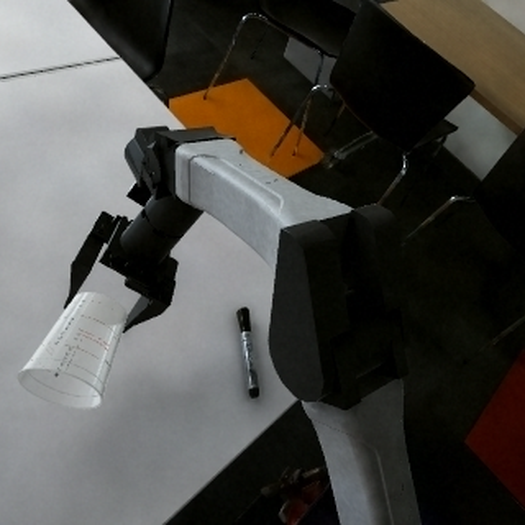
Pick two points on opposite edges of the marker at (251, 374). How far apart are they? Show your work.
Physical span ≈ 9.9 cm
Edge pixels: (245, 331), (255, 398)
Span in pixels = √((255 - 245)² + (398 - 331)²) = 68 px
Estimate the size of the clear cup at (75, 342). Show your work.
Physical span ≈ 13.6 cm
Edge pixels: (55, 403), (92, 292)
Span in pixels = √((92 - 55)² + (403 - 292)²) = 117 px
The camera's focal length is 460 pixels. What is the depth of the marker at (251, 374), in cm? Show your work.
Distance = focal length × physical span / span in pixels = 460 × 9.9 / 68 = 67.0 cm
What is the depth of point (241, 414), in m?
0.634
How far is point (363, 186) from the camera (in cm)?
220.7
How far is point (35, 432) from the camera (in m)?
0.536
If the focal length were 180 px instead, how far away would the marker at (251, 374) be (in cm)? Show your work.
Distance = focal length × physical span / span in pixels = 180 × 9.9 / 68 = 26.2 cm
